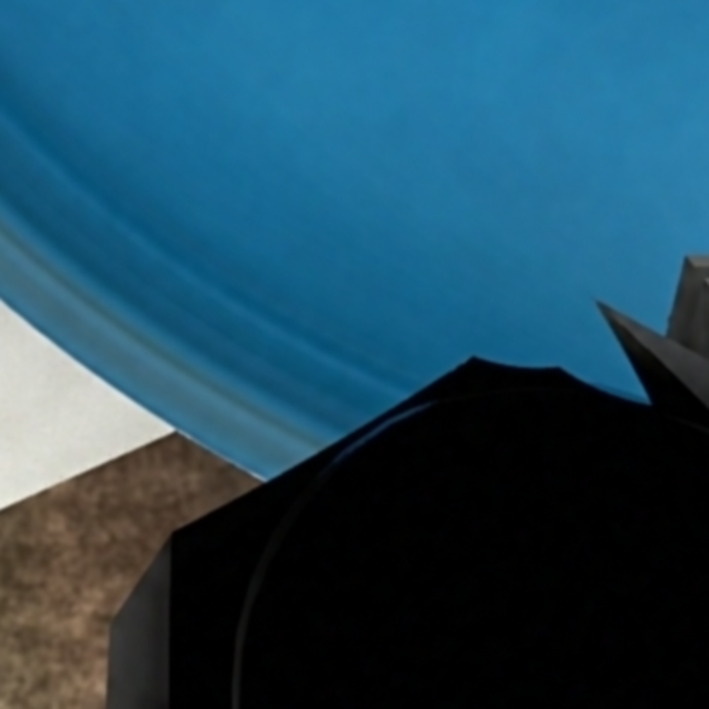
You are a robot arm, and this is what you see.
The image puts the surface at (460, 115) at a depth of 0.21 meters.
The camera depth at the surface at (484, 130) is 0.22 meters.
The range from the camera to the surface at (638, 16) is 0.21 meters.
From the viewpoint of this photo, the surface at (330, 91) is 0.21 meters away.
